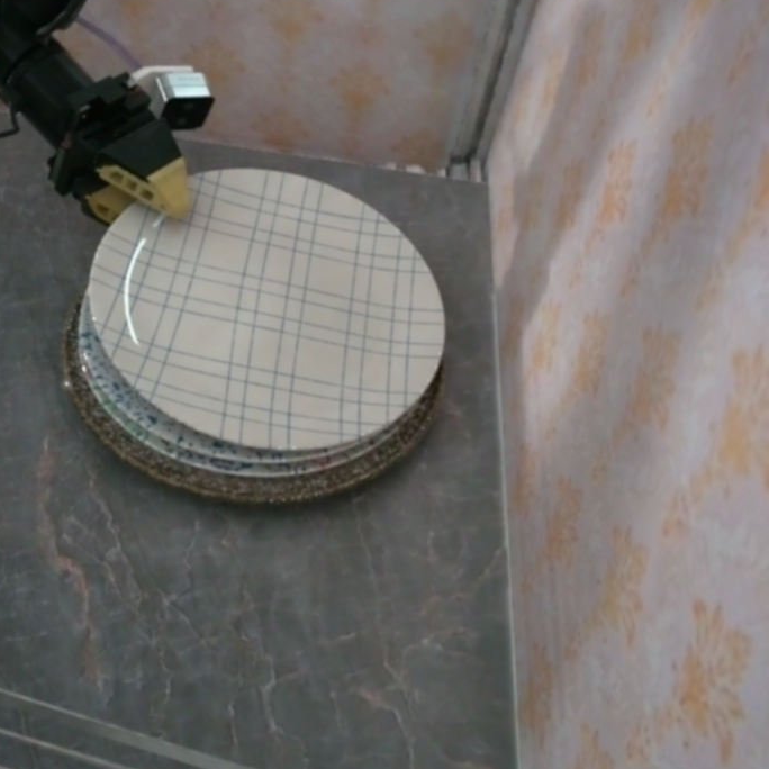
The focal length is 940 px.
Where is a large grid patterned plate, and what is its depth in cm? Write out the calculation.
Pixel: (296, 335)
Opposite edges: (96, 253), (437, 366)
Span in the image = √((437 − 96)² + (366 − 253)²) = 359 px
Real span ≈ 25.1 cm
Distance from the camera = focal length × real span ÷ span in the image = 940 × 25.1 ÷ 359 = 65.7 cm
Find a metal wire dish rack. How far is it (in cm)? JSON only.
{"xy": [183, 753], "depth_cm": 39.9}
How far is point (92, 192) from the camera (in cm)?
68.2
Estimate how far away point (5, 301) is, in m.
0.70
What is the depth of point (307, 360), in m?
0.65
